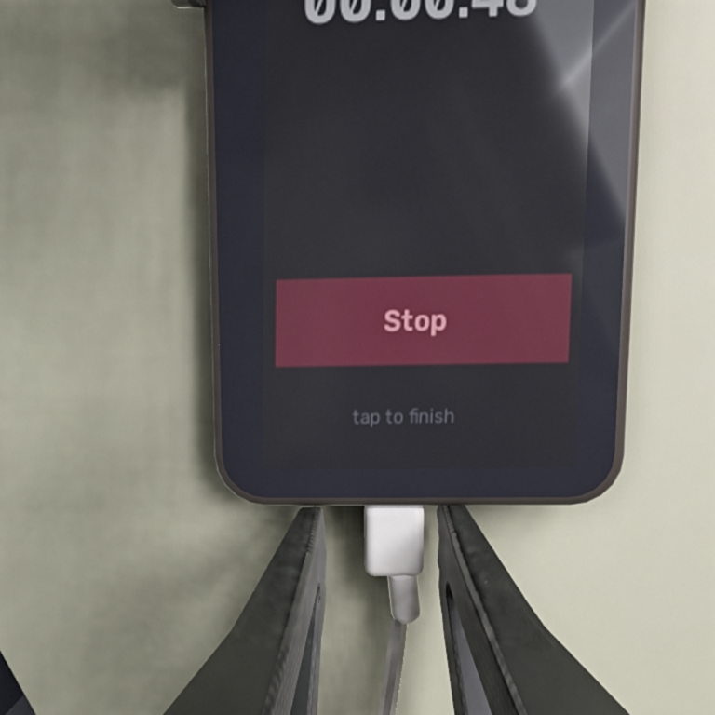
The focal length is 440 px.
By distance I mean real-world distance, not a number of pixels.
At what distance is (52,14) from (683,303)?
0.163m

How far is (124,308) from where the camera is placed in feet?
0.357

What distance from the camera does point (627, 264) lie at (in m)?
0.086

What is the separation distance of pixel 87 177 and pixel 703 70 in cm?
14.5

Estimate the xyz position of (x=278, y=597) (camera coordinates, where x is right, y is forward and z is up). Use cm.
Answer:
(-1.2, 6.9, -3.7)

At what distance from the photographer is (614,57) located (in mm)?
83

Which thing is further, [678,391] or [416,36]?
[678,391]

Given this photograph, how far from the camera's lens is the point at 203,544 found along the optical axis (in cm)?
11.3

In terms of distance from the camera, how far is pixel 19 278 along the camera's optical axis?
0.109 meters

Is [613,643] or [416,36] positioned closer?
[416,36]

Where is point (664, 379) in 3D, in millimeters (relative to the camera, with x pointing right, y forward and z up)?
(74, 106, -5)

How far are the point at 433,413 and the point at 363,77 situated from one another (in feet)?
0.218

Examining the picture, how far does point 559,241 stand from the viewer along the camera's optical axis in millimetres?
86

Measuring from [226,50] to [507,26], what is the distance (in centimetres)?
5.3

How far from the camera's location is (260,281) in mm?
88

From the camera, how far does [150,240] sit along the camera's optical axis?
4.22 inches
